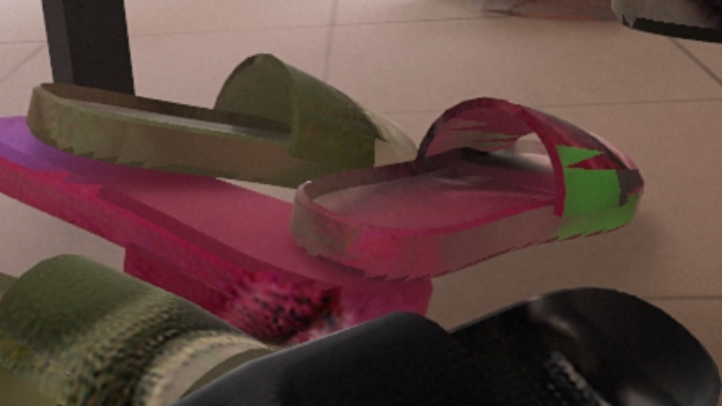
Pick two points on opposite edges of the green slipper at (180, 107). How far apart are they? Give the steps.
Real span ~ 21.0 cm
Edge pixels: (32, 87), (411, 139)
Apparent span = sqrt((411 - 32)**2 + (139 - 87)**2) = 383 px
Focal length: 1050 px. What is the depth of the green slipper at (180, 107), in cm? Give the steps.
Depth = focal length * real span / apparent span = 1050 * 21.0 / 383 = 57.6 cm
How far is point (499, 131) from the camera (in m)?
0.59
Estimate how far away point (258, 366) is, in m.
0.34
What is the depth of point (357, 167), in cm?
55.7
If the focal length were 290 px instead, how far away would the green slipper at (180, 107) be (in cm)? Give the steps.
Depth = focal length * real span / apparent span = 290 * 21.0 / 383 = 15.9 cm
